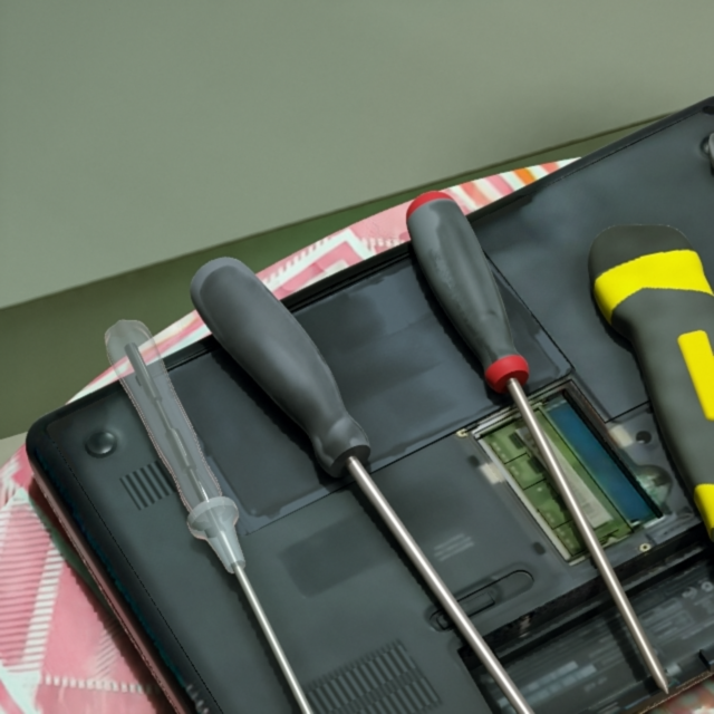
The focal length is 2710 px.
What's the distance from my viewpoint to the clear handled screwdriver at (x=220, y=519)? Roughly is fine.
1.01 meters
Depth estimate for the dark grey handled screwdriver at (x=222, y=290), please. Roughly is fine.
1.06 meters
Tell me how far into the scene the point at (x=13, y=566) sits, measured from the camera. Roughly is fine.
1.06 meters
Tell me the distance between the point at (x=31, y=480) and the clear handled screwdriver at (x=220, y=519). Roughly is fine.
0.11 meters
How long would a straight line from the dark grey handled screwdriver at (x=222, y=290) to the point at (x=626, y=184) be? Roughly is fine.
0.18 meters
